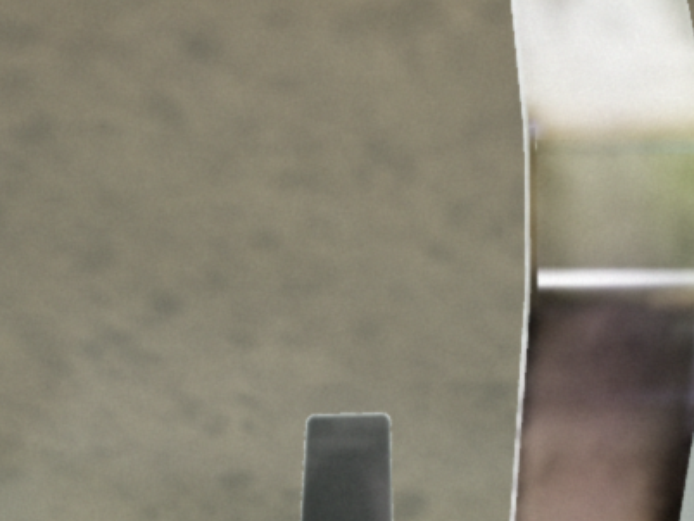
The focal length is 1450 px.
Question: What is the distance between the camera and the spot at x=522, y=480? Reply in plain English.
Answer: The spot at x=522, y=480 sits about 10.6 cm away.

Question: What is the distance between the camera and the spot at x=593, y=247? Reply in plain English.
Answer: The spot at x=593, y=247 sits about 9.6 cm away.

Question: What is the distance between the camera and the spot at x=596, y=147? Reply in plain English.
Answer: The spot at x=596, y=147 sits about 9.6 cm away.

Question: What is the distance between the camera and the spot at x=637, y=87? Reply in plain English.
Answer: The spot at x=637, y=87 sits about 9.8 cm away.

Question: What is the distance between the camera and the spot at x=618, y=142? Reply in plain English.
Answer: The spot at x=618, y=142 sits about 9.6 cm away.

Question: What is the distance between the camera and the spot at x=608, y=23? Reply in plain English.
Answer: The spot at x=608, y=23 sits about 10.1 cm away.

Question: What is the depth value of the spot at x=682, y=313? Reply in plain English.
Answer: Somewhere near 9.7 cm.

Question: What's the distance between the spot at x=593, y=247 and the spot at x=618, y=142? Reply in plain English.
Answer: Approximately 0.7 cm.

